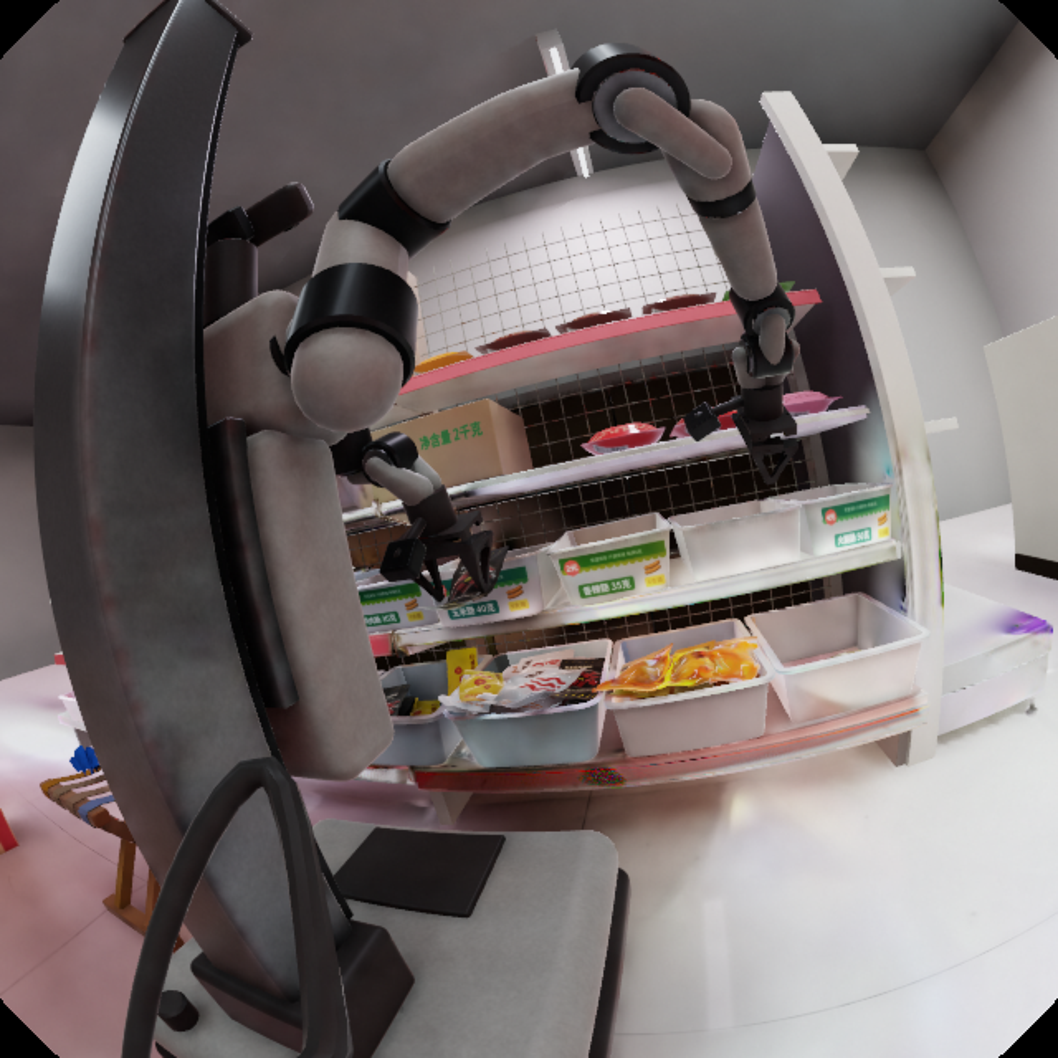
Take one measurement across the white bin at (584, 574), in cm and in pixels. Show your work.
Physical size: about 18.1 cm
Edges: (557, 573), (669, 549)
Size in pixels = sqrt((669 - 557)^2 + (573 - 549)^2) = 115 px
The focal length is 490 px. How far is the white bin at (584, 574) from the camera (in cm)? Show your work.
Depth = focal length * physical size / size in pixels = 490 * 18.1 / 115 = 77.1 cm
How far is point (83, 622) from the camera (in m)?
0.20
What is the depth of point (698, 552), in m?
0.73
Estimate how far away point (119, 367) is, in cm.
21.6
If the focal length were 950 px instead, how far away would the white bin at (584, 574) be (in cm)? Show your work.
Depth = focal length * physical size / size in pixels = 950 * 18.1 / 115 = 149.5 cm
